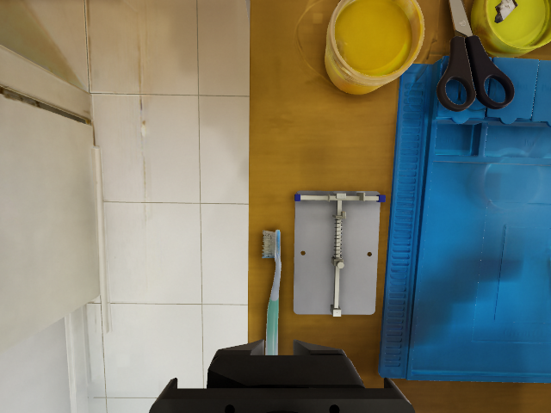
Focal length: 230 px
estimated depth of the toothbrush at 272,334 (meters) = 0.212
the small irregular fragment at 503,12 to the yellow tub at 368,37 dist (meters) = 0.137
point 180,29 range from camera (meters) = 0.888
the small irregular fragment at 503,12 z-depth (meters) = 0.199
